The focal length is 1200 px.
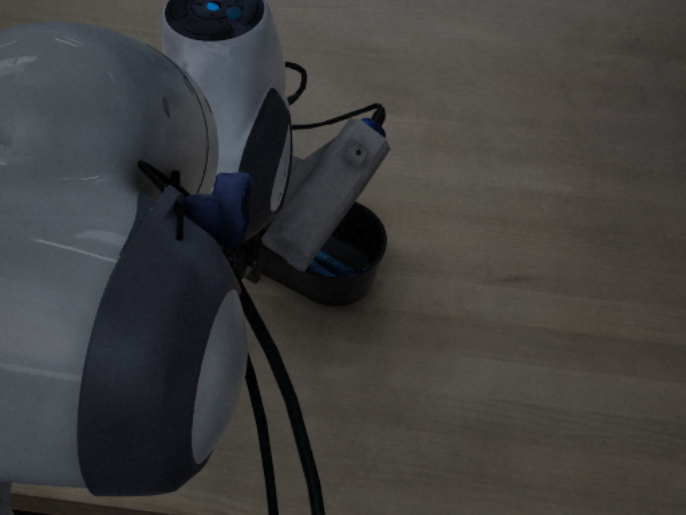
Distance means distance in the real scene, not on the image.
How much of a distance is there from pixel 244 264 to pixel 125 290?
26.10 inches

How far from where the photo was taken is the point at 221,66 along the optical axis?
2.663ft

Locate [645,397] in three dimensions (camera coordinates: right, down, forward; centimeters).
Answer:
(28.0, 13.0, 110.9)

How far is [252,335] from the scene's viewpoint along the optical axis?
1136 millimetres

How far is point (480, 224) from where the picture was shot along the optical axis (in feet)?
4.012

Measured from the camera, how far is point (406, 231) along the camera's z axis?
1215 millimetres

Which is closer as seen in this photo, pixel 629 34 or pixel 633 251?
pixel 633 251

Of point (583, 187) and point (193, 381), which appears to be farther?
point (583, 187)

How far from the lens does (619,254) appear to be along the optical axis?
1206 mm

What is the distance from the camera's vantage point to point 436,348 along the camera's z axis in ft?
3.721

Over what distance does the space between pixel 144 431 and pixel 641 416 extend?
2.516 feet

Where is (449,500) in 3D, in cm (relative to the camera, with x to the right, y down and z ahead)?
(9.3, 21.2, 104.2)

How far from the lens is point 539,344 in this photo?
1140mm

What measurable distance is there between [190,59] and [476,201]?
49.6 centimetres

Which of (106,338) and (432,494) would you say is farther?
(432,494)

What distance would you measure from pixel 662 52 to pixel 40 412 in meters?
1.109

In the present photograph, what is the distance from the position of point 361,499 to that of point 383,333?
17.3cm

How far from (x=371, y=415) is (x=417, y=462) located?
0.061 metres

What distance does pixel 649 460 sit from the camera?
107.1 cm

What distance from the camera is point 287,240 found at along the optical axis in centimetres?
93.4

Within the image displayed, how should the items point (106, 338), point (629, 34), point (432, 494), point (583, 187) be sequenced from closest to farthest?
point (106, 338), point (432, 494), point (583, 187), point (629, 34)

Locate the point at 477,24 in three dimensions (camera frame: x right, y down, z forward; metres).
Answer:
(0.157, -0.271, 1.396)

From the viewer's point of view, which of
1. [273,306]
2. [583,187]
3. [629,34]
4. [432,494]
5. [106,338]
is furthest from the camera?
[629,34]
